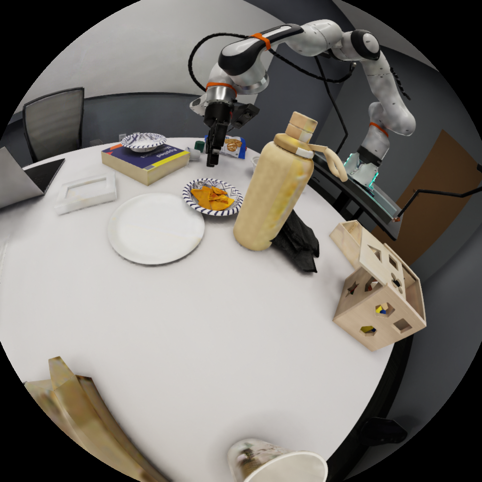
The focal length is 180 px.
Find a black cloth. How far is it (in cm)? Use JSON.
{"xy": [288, 240], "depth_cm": 36.6}
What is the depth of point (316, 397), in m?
0.192
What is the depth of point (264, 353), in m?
0.233
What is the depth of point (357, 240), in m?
0.526
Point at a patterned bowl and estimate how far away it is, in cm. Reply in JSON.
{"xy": [144, 140], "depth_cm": 47.5}
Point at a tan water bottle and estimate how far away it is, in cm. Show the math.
Pixel: (258, 204)
Opposite edges: (247, 189), (292, 209)
Size in the image = √((292 - 247)² + (209 - 189)²) = 49 px
Real size ≈ 8.5 cm
Depth = focal length × real size / size in the image = 180 × 8.5 / 49 = 31.2 cm
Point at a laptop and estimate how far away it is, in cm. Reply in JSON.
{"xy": [47, 180], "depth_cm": 29.4}
